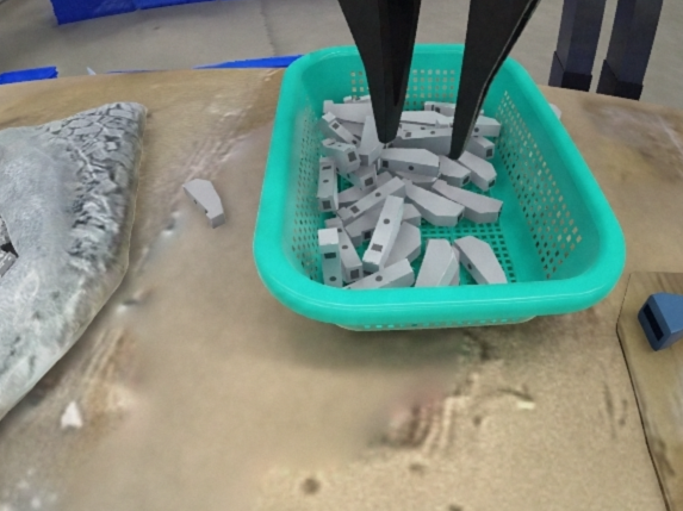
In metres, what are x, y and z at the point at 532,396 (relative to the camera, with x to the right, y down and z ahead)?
(0.085, 0.062, 0.192)

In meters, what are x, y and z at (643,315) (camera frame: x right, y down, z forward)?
(0.153, 0.031, 0.205)

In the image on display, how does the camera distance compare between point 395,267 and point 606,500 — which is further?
point 395,267

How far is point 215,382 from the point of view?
0.667 feet

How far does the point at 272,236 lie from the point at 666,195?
269mm

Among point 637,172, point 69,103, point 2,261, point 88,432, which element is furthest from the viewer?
point 69,103

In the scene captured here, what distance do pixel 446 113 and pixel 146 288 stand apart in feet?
0.732

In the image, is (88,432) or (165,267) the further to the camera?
(165,267)

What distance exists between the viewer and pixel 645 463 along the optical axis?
0.164 metres

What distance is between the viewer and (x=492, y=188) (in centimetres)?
27.9

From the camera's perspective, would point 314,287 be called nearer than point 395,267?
Yes

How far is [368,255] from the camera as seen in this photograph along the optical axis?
0.220 m

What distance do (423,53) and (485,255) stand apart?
6.03 inches

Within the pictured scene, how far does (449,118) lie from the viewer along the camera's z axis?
0.289m

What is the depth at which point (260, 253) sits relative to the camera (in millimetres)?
180

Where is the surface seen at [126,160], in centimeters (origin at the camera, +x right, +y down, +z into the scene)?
(-14.2, -6.3, 28.6)

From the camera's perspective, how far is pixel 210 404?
7.73 inches

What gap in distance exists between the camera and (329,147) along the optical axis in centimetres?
27.3

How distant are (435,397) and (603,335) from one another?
0.093 metres

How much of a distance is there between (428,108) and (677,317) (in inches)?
8.13

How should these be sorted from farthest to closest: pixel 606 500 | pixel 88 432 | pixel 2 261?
1. pixel 2 261
2. pixel 88 432
3. pixel 606 500

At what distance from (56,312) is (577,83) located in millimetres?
750

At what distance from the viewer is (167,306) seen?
0.762ft
